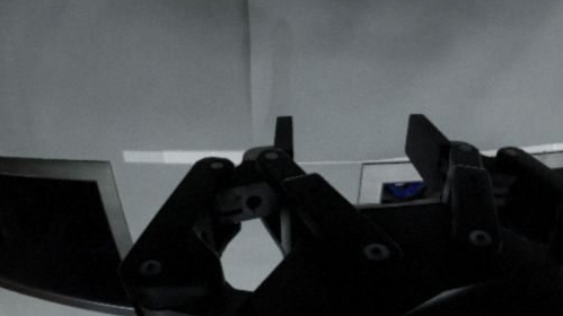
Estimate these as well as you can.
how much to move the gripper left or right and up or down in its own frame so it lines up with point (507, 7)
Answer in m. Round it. Move the gripper 0.12 meters to the right and 0.06 meters up.
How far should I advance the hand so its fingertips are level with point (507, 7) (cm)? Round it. Estimated 5 centimeters.
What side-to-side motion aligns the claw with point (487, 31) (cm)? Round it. That's 10 centimeters to the right.
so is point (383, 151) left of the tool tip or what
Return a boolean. false
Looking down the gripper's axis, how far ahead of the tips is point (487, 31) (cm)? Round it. 5 centimeters.
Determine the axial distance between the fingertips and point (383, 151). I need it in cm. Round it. Around 5 centimeters to go.
